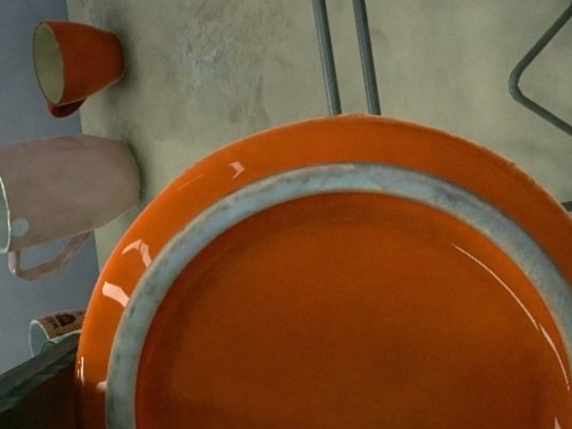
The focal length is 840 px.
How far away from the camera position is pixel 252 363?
0.121 meters

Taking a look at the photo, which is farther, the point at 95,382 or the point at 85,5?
the point at 85,5

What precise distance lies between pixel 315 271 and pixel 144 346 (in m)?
0.027

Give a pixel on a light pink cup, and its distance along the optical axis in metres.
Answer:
(24, 191), 0.619 metres

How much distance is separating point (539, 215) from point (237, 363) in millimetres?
48

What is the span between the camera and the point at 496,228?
113 millimetres

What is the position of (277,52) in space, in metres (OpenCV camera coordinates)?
(-0.005, -0.096, 0.493)

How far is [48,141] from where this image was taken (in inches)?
25.82

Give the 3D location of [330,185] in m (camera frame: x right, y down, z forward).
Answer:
(0.006, -0.004, 0.115)

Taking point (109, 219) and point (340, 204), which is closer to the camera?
point (340, 204)

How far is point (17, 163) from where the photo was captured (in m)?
0.624

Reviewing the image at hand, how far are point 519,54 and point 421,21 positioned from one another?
0.060 metres

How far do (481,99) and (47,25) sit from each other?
0.381 meters

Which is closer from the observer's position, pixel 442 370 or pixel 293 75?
pixel 442 370

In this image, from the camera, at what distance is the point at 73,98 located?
64.5cm

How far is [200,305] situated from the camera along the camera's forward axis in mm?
122

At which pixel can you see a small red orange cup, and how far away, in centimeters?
(76, 59), 62.7 centimeters

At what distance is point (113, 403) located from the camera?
11.9 cm

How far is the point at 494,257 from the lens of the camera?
11.6 centimetres
